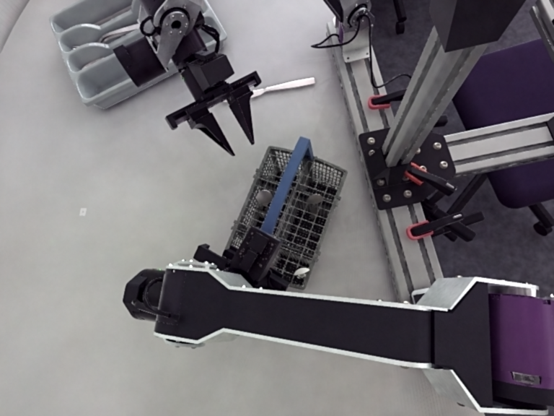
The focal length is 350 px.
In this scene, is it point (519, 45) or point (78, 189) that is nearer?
point (78, 189)

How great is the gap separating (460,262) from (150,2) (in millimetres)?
1346

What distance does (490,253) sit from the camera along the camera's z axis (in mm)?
1346

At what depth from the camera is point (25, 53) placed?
898mm

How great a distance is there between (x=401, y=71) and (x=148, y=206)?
134.2 cm

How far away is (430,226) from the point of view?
0.61m

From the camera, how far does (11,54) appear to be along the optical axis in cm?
90.2

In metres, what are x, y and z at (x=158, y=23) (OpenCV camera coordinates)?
(-0.154, -0.240, 0.451)

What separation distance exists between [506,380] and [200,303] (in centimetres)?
21.7

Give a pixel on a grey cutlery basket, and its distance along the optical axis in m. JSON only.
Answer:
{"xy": [282, 192], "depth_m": 0.493}

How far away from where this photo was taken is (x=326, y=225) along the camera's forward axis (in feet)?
1.88

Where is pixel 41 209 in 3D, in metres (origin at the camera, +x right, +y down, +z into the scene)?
(-0.527, 0.002, 0.776)

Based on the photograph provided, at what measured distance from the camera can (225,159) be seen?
2.485 ft

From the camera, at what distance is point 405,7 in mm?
1673

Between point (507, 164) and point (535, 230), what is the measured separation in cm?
90.6

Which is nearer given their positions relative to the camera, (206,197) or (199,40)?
(199,40)

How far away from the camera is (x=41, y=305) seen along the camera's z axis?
28.29 inches

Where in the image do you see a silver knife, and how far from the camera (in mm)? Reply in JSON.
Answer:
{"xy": [311, 80], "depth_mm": 777}

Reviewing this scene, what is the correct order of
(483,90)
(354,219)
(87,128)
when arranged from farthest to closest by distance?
(483,90) → (87,128) → (354,219)
